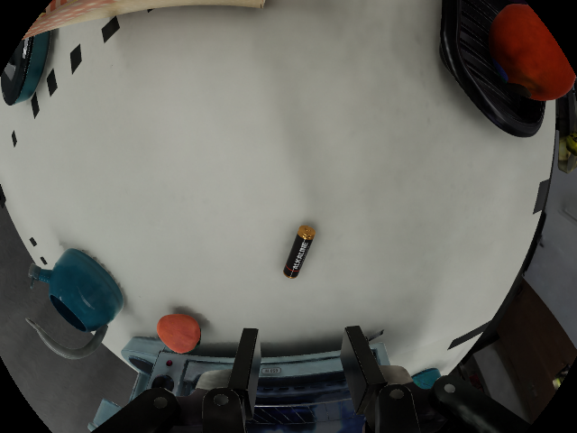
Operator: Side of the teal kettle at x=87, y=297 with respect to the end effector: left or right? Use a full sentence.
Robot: With the gripper as reference, the teal kettle sits to the left.
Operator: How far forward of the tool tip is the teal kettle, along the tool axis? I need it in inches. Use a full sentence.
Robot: For the fingertips to be even with the teal kettle, the arm must advance 3.0 in.
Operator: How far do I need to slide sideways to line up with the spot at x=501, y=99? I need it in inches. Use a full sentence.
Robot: I need to move sideways to line up with the spot at x=501, y=99, and the move is 7.6 in to the right.
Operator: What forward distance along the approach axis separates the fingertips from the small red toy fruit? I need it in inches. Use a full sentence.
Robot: The approach-axis offset between the TCP and the small red toy fruit is 3.8 in.
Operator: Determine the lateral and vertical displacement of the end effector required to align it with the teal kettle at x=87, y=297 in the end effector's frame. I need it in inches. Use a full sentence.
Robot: To line the gripper up with the teal kettle at x=87, y=297 in its own frame, it should move 9.9 in to the left and 1.9 in down.
